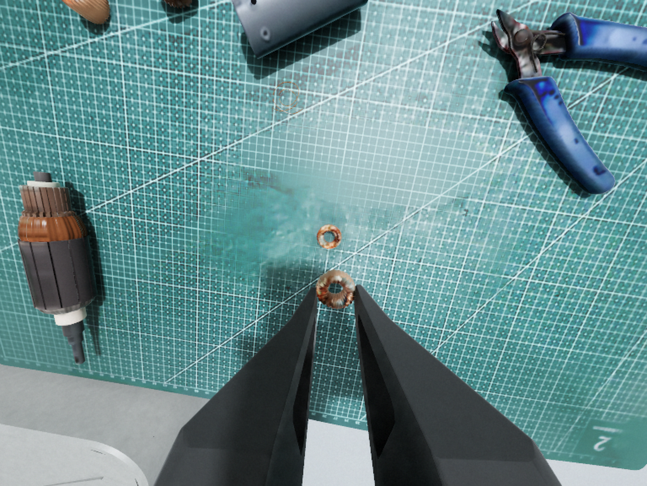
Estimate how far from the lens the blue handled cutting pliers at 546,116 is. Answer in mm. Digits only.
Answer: 114
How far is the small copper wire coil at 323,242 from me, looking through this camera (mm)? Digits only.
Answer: 140
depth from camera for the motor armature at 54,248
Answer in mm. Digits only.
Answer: 131
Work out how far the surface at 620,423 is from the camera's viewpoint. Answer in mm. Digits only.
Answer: 168
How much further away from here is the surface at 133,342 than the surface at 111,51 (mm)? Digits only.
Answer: 49
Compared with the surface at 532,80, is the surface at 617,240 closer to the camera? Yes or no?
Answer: no
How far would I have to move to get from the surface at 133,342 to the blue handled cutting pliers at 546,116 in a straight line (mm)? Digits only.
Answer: 340
